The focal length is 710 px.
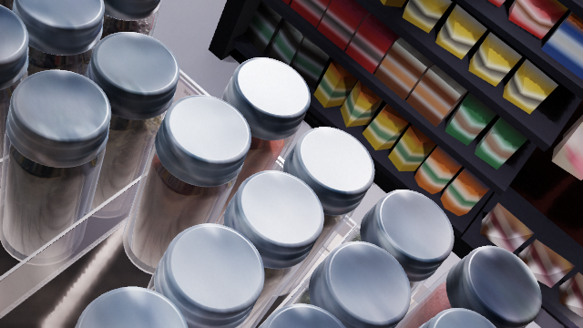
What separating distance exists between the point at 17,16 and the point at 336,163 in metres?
0.162

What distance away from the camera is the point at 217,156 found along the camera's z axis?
0.316 meters

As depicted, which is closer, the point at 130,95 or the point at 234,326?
the point at 234,326

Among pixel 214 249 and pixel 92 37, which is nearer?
pixel 214 249

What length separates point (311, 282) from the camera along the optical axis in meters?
0.311

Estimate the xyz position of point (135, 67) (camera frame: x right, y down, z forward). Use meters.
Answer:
(-0.073, -0.045, 0.330)

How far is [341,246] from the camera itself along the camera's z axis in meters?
0.311

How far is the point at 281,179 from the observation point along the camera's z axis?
0.321 meters

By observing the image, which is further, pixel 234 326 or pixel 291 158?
pixel 291 158

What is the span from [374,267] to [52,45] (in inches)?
7.18

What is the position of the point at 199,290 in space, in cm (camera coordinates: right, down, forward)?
(-3.5, 4.9, 27.4)

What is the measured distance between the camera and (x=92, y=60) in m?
0.325

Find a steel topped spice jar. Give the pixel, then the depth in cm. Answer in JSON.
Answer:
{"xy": [203, 135], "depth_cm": 32.0}

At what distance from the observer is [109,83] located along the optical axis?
0.320 meters

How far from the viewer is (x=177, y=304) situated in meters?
0.274

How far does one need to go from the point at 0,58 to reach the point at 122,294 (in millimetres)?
121

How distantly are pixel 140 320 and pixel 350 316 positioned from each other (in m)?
0.086

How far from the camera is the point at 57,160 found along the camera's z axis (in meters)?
0.301
